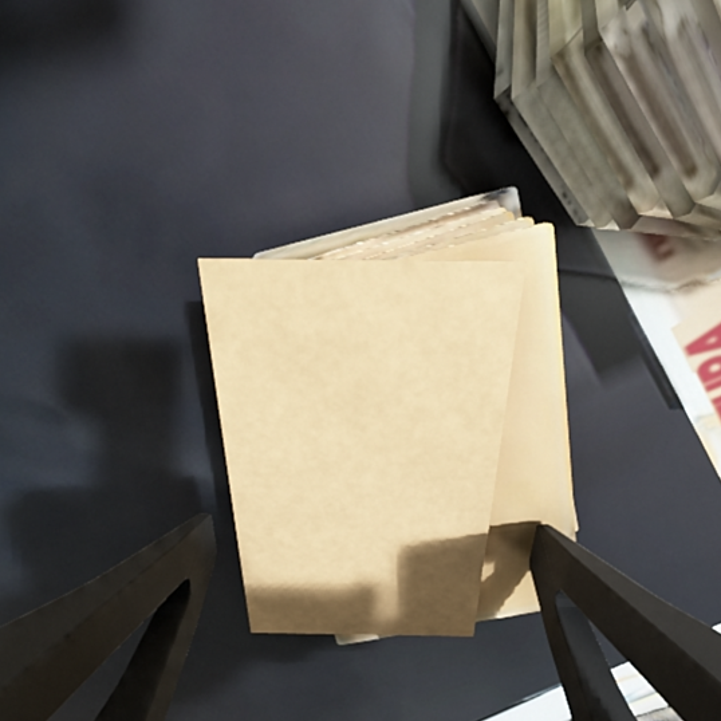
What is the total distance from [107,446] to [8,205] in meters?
0.079

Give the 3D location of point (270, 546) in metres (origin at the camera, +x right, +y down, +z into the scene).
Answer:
(-0.023, 0.048, 0.104)

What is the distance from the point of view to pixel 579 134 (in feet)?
0.282

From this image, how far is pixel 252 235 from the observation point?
11.8 cm

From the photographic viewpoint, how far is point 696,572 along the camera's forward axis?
0.512ft

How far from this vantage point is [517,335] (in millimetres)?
86

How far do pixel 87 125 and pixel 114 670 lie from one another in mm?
221

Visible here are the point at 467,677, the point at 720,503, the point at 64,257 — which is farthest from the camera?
the point at 467,677

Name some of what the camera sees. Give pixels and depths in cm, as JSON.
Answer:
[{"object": "brown kraft cards", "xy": [413, 363], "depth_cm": 8.6}]

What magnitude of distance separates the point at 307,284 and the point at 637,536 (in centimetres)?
15.7

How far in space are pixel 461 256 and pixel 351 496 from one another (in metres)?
0.060

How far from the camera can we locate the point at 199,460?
14.5 centimetres

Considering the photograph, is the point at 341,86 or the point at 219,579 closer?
the point at 341,86

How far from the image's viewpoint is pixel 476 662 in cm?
17.8

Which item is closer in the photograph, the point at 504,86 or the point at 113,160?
the point at 504,86

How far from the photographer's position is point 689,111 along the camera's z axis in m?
0.079

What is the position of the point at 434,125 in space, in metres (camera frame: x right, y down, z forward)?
(0.020, -0.061, 0.106)

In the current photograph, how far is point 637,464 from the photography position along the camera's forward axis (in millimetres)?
140
